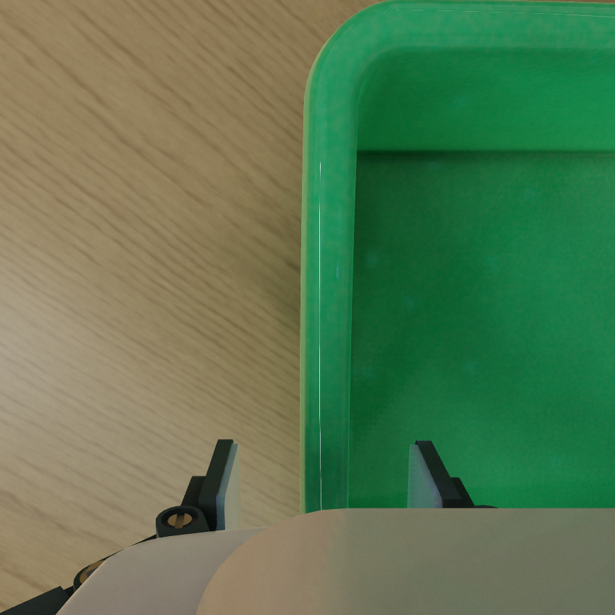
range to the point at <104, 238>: 27 centimetres
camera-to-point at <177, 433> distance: 29 centimetres
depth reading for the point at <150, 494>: 30 centimetres
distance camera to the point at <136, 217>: 27 centimetres
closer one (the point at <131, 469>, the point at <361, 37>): The point at <361, 37>
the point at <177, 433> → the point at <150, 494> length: 4 centimetres
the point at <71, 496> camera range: 29 centimetres
